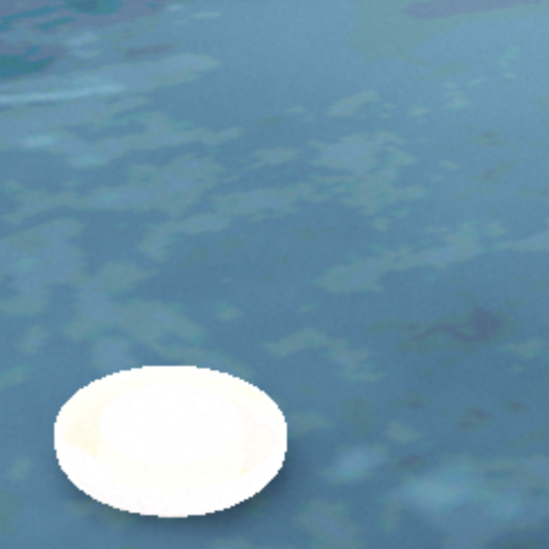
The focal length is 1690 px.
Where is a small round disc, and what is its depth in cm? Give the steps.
Pixel: (233, 455)
Opposite edges: (56, 440), (286, 440)
Size in pixels = 286 - 56 = 230 px
Actual size ≈ 2.9 cm
Distance from the camera = focal length × actual size / size in pixels = 1690 × 2.9 / 230 = 21.3 cm
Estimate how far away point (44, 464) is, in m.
0.218
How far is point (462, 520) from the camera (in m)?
0.212
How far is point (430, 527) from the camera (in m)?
0.211
